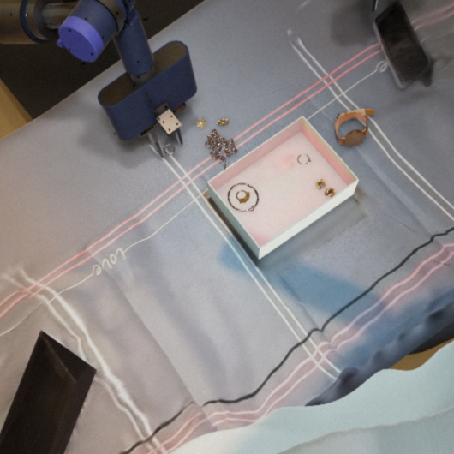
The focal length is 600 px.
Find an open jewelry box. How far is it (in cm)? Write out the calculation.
Pixel: (293, 189)
Edges: (230, 222), (333, 150)
Size in the image = sqrt((333 - 230)^2 + (222 - 150)^2) = 126 px
Physical size: about 21.1 cm
Depth = focal length * physical size / size in the image = 600 * 21.1 / 126 = 100.5 cm
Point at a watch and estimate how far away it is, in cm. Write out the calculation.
Pixel: (357, 140)
Edges: (355, 109), (355, 145)
Size in the image = 145 - 109 = 36 px
Physical size: about 6.3 cm
Depth = focal length * physical size / size in the image = 600 * 6.3 / 36 = 105.0 cm
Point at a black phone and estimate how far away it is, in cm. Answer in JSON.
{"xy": [410, 58], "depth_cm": 106.8}
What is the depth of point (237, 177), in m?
1.068
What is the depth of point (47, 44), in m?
1.542
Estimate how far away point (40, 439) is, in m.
0.930
